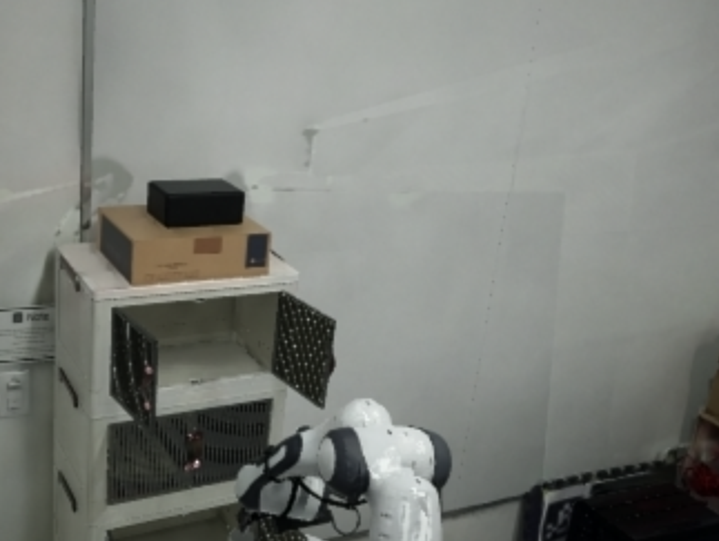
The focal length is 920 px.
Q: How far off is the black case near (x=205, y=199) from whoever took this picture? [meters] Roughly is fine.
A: About 1.9 m.
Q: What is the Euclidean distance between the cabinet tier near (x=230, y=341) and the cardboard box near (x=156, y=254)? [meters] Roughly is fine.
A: roughly 0.5 m
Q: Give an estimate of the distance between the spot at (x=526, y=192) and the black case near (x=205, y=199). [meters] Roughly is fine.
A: The distance is about 1.1 m.
